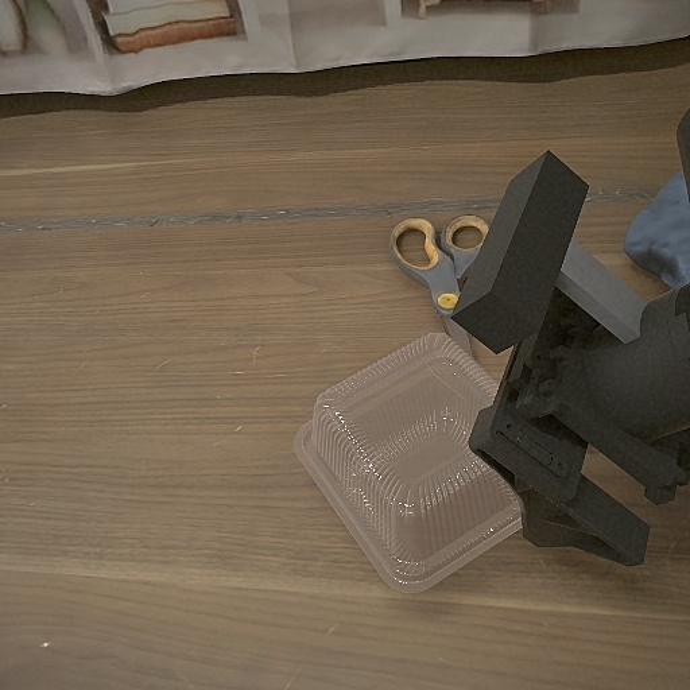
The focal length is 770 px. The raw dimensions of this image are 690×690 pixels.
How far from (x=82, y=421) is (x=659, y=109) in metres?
0.585

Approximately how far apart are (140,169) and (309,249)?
24.8 cm

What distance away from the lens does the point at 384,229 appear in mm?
666

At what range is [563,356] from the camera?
33.7 cm

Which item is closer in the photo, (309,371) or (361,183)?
(309,371)

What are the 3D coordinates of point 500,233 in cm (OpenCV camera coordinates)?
(6.4, -4.6, 31.5)

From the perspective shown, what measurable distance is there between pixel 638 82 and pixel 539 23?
11.9cm

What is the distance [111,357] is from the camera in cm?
61.1

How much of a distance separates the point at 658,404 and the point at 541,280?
0.246ft

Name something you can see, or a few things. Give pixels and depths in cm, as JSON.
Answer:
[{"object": "clear clamshell container", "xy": [386, 473], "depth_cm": 39.2}]

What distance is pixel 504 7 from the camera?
28.75 inches

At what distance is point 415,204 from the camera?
0.684m

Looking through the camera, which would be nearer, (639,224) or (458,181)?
(639,224)

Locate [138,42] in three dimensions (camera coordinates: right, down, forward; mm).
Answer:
(-220, -322, 818)

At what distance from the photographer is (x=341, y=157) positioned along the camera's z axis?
2.475 feet

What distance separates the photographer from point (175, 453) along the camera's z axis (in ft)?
1.751

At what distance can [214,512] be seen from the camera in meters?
0.495

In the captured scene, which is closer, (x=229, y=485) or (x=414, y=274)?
(x=229, y=485)
